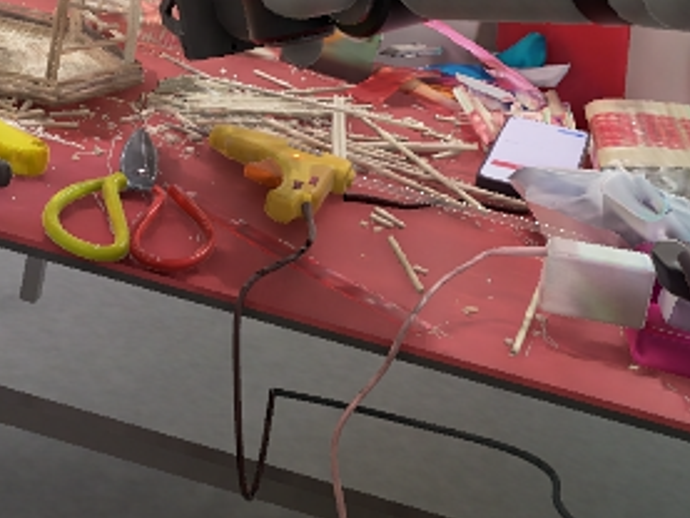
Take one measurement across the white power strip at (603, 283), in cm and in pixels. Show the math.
Actual span ≈ 6.4 cm
Edge pixels: (540, 272), (652, 293)
Span in pixels = sqrt((652 - 540)^2 + (293 - 272)^2) = 114 px
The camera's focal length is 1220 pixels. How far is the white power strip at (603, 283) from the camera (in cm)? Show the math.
Distance = focal length * actual span / span in pixels = 1220 * 6.4 / 114 = 68.5 cm
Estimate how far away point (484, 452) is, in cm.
198.7
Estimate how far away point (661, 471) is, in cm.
205.0
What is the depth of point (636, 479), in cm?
201.0
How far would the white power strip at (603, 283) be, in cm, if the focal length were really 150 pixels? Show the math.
Distance = focal length * actual span / span in pixels = 150 * 6.4 / 114 = 8.4 cm
